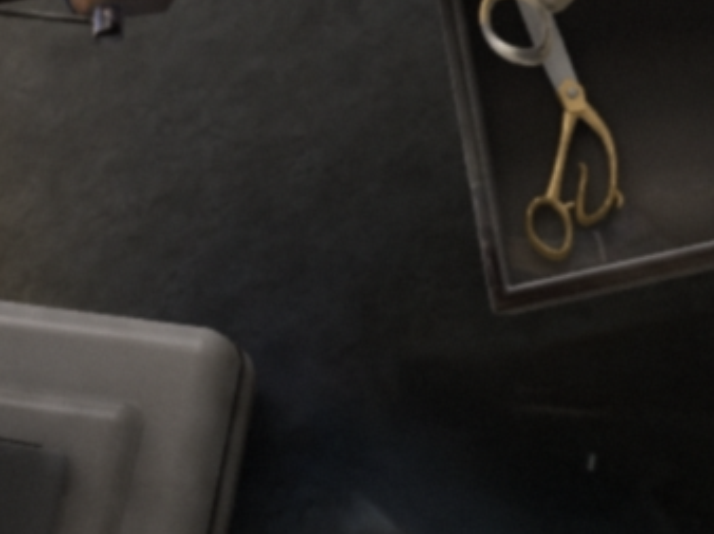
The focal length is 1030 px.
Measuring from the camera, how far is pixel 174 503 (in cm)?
144.0

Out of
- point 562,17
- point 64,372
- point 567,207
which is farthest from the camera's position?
point 64,372

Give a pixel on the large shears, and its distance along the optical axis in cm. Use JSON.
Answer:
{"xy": [565, 81], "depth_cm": 87.4}

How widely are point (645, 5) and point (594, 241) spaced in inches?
9.10

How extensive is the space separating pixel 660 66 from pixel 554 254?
0.20 metres

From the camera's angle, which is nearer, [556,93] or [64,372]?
[556,93]

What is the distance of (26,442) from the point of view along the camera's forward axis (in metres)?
1.44

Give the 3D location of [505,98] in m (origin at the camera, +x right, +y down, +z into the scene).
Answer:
(0.133, -0.150, 0.896)

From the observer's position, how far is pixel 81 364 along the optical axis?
4.918 feet

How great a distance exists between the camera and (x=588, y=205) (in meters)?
0.86

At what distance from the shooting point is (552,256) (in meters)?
0.84

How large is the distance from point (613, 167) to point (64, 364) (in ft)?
3.04

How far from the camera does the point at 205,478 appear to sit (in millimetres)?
1478

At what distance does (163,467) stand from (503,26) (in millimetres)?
826

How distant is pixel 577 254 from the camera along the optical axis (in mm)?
853

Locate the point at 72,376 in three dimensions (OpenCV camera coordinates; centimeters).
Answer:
(-39.4, 15.1, 149.6)

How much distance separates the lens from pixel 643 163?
2.840 ft

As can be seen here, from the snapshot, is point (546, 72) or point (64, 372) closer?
point (546, 72)
